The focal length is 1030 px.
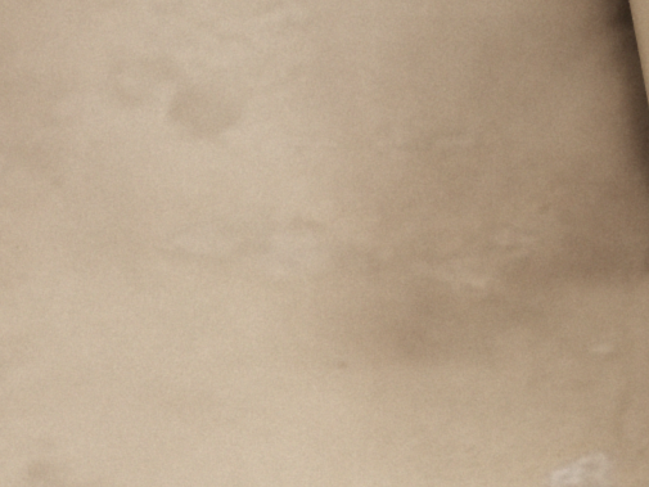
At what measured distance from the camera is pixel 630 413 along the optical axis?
226 millimetres

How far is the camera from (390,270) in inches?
8.04

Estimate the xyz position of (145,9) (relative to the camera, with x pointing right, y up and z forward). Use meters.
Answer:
(-0.030, 0.039, 0.173)

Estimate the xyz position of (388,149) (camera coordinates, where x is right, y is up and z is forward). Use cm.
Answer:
(1.2, 1.7, 18.8)

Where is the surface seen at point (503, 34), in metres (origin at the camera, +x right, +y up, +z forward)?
(0.030, 0.035, 0.174)

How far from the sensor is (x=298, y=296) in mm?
209

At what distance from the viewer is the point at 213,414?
230 mm

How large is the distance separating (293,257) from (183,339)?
3.2cm

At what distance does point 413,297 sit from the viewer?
20.8cm

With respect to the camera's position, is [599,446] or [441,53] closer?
[441,53]

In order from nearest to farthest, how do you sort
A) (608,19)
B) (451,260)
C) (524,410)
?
(608,19) < (451,260) < (524,410)

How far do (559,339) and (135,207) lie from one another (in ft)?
0.297

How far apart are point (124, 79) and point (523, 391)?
0.352 ft

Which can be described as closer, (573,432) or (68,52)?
(68,52)

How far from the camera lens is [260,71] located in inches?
7.07

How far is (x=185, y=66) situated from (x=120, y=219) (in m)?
0.036

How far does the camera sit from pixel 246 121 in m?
0.185

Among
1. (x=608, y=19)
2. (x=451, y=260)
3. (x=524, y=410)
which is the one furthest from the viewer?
(x=524, y=410)

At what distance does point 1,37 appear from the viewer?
0.177 m

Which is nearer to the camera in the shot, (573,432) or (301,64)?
(301,64)

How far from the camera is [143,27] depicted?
0.575 ft

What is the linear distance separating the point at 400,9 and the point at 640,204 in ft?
0.198
